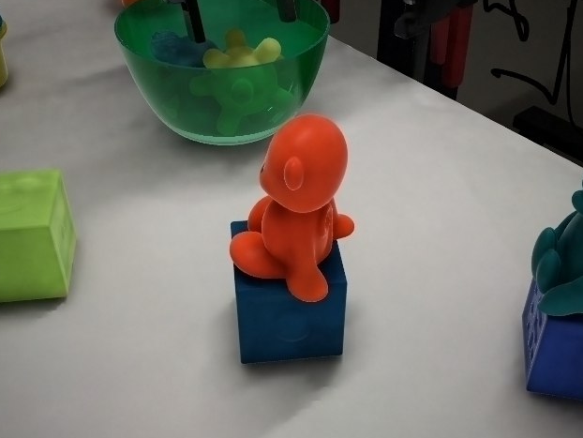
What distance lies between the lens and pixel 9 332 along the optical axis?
0.39 m

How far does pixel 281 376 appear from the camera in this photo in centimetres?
37.1

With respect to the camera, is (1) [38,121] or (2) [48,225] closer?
(2) [48,225]

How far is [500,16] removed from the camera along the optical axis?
2212mm

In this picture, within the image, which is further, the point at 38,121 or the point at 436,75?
the point at 436,75

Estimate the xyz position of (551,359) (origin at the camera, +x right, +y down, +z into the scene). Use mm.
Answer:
(125, 68, 346)

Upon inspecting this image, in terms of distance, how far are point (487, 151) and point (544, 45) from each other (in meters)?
1.69

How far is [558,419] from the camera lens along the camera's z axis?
13.81 inches

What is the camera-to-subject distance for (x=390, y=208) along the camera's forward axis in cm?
48.0

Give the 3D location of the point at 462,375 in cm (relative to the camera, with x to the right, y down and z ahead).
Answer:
(8.8, 8.1, 37.2)

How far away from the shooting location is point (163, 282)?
42.4 cm

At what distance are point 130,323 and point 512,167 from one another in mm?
290

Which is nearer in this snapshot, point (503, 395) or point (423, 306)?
point (503, 395)

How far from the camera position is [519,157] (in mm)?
527

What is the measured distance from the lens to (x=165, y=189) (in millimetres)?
495

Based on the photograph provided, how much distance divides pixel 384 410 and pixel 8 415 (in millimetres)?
184

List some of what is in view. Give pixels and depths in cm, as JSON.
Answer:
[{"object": "orange toy", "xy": [315, 162], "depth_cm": 30.8}]

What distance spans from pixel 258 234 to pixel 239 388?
0.08 meters
